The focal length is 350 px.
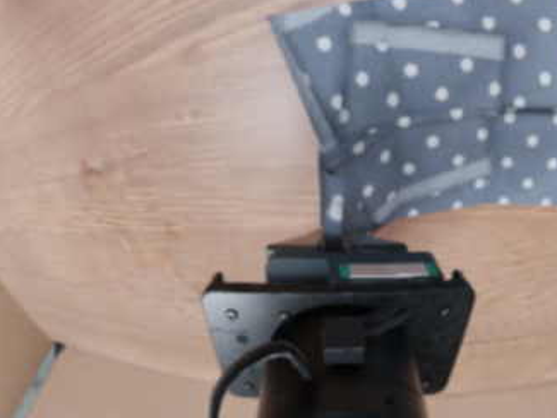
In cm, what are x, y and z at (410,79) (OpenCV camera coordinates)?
(8.0, -8.0, 19.3)

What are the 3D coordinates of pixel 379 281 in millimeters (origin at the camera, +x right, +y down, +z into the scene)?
(36, 27, 120)

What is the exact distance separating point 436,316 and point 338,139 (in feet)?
0.40

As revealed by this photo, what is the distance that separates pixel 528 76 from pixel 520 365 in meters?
0.43

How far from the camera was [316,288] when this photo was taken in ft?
0.39

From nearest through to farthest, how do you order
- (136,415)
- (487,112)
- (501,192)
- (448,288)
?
1. (448,288)
2. (487,112)
3. (501,192)
4. (136,415)

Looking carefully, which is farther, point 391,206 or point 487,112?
point 391,206

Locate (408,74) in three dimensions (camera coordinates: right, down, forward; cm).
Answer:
(7.8, -8.3, 19.1)

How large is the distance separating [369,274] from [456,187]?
0.15 m

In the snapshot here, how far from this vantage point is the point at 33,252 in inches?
18.84

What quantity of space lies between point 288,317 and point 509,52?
0.653ft

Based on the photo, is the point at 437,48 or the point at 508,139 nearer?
the point at 437,48

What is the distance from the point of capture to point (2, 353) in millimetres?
601

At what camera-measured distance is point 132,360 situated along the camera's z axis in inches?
24.94

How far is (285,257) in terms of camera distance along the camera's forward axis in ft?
0.45

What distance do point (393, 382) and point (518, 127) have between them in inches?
7.68

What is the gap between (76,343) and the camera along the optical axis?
69.0 cm

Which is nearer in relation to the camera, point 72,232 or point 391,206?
point 391,206

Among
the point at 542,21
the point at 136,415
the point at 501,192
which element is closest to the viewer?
the point at 542,21

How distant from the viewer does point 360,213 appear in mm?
230

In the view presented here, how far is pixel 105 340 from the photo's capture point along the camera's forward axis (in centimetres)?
60.6

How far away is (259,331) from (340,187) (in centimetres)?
10.5

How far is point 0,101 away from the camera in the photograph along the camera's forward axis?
0.30 metres
